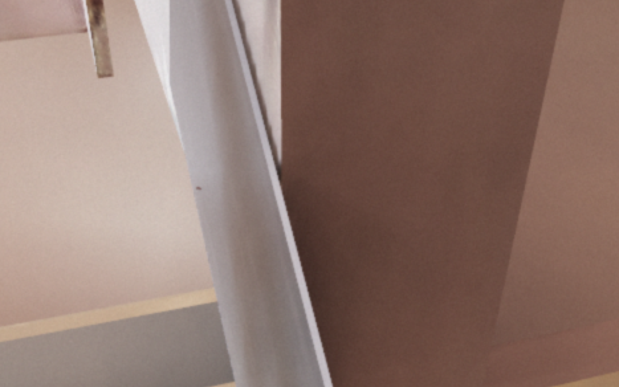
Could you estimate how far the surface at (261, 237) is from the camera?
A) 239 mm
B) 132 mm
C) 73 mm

B)

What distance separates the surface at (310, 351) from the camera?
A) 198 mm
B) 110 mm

B)

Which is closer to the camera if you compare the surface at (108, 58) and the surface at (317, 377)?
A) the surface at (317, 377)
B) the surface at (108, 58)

A)

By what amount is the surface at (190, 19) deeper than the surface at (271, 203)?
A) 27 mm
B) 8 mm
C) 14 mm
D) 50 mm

D)

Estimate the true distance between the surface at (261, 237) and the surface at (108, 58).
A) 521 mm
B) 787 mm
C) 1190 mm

A)

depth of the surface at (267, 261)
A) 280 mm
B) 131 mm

B)

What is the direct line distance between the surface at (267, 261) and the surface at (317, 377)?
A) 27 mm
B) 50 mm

A)

